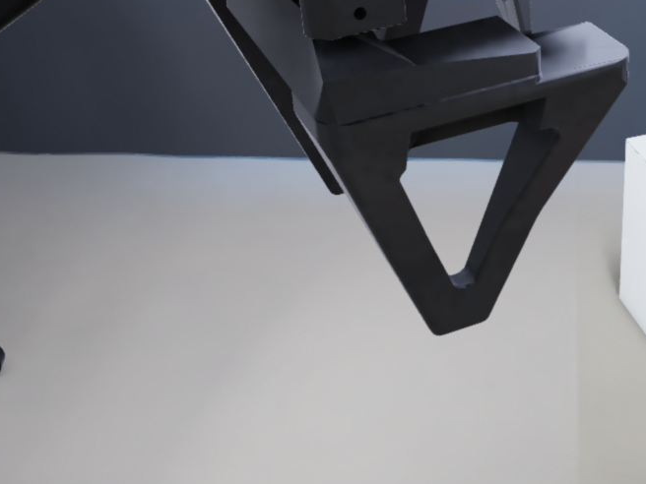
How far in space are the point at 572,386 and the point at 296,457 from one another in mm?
427

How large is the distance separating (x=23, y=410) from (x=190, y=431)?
274 millimetres

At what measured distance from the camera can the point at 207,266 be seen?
2137mm

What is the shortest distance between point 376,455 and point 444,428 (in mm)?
110

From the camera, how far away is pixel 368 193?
23.4 cm

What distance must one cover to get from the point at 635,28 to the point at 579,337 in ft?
2.024

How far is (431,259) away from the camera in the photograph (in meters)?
0.261

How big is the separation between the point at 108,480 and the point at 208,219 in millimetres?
663

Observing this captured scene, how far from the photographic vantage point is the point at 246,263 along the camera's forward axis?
2132 mm

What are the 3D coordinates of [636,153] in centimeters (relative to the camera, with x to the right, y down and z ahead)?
(47.1, -13.2, 173.7)

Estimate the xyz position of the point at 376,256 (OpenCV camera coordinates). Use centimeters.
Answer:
(9.6, 2.5, 210.9)

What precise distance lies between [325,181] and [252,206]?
195.9cm

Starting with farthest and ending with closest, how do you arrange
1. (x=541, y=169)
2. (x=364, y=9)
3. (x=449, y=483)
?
(x=449, y=483) > (x=541, y=169) > (x=364, y=9)

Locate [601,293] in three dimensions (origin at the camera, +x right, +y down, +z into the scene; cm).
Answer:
(46.6, 8.8, 195.3)

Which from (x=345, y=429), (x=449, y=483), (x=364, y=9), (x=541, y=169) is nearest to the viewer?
(x=364, y=9)

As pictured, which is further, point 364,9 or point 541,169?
point 541,169

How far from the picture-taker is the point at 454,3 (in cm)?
215.5

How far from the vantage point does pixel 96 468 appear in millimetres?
1748

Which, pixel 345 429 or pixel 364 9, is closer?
pixel 364 9

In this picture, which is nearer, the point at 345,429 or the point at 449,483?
the point at 449,483

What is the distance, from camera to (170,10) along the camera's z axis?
2.279 m

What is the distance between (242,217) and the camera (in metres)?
2.257

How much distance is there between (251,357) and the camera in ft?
6.281
